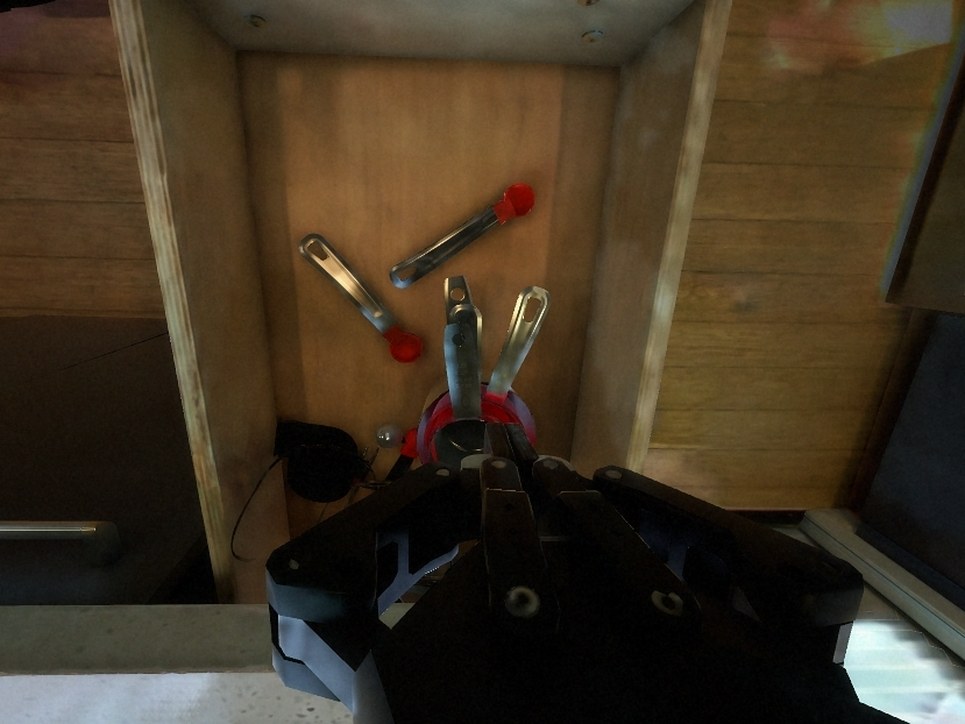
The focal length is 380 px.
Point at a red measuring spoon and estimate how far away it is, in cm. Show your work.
Location: (425, 258)
Endpoints: (394, 285), (533, 190)
Size in pixels = √((533 − 394)² + (285 − 190)²) = 168 px
Physical size ≈ 11.4 cm
Depth = focal length × physical size ÷ size in pixels = 380 × 11.4 ÷ 168 = 25.8 cm
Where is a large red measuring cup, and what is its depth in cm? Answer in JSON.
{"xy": [517, 350], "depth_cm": 24.4}
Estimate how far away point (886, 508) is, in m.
1.110
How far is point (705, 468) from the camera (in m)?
1.232
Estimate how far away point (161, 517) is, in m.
0.292
